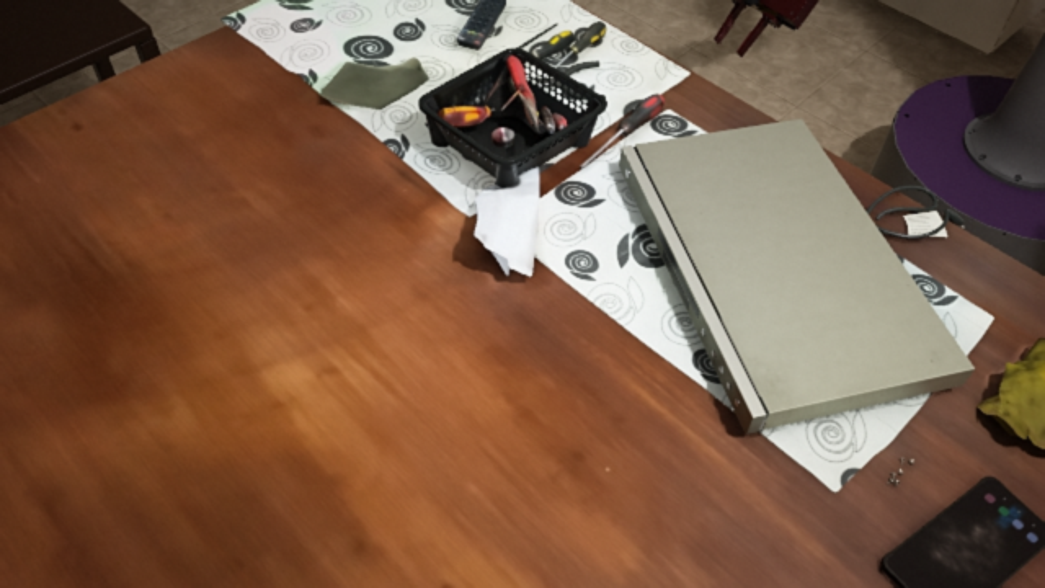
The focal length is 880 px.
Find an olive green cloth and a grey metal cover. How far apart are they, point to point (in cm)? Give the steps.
Olive green cloth: pixel (377, 87), depth ≈ 130.2 cm
Grey metal cover: pixel (820, 288), depth ≈ 102.5 cm
Difference in the image plane ≈ 63.3 cm
Depth difference = 130.2 - 102.5 = 27.7 cm
Straight-line distance = sqrt(difference in the image plane^2 + depth difference^2) = sqrt(63.3^2 + 27.7^2) = 69.1 cm
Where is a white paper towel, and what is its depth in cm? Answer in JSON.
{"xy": [516, 240], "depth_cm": 106.6}
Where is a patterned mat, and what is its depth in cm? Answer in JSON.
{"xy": [603, 234], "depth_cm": 112.8}
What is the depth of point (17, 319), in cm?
102.3
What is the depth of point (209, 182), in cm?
117.3
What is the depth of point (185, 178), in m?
1.18
